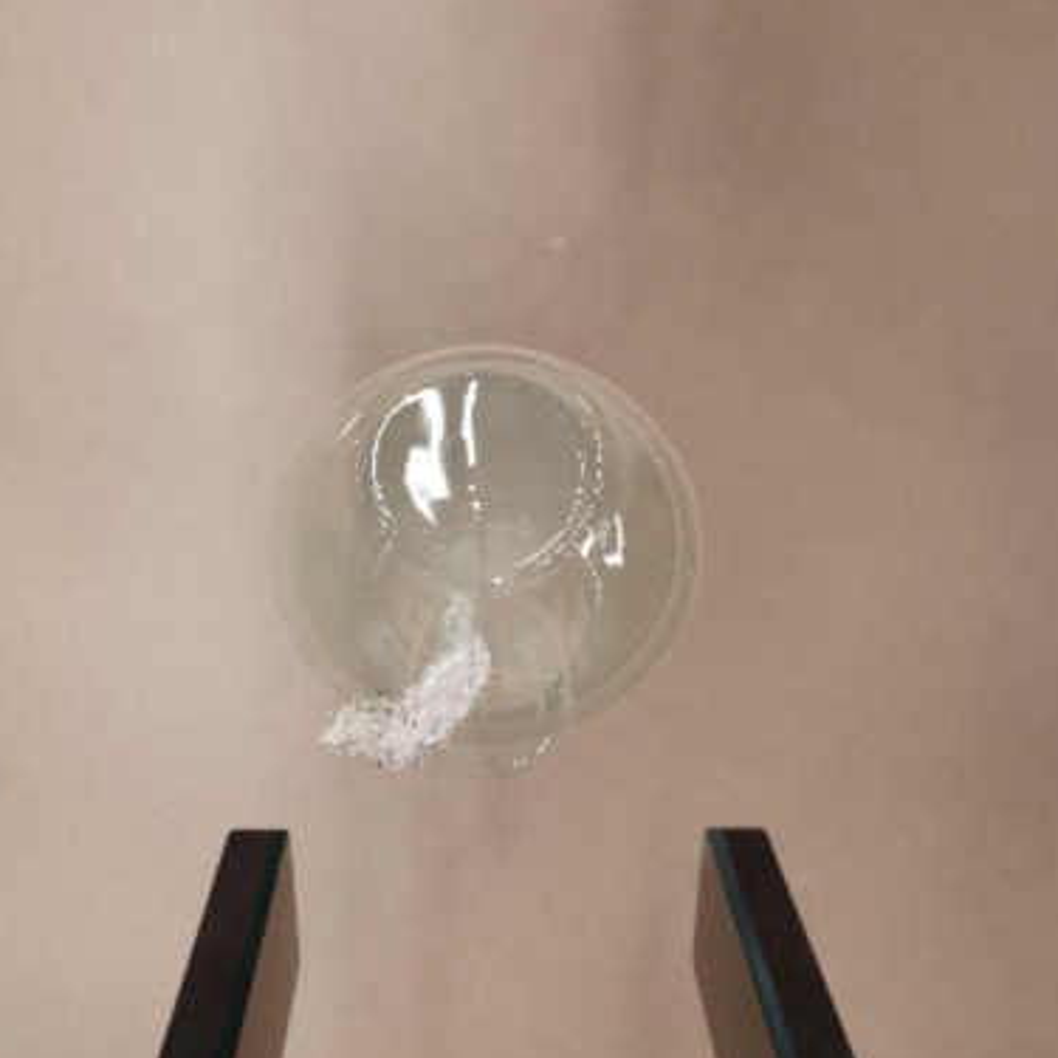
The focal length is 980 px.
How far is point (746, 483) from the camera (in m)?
0.222
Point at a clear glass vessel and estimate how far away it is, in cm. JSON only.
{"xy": [529, 571], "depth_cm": 15.0}
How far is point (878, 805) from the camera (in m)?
0.254
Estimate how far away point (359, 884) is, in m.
0.263
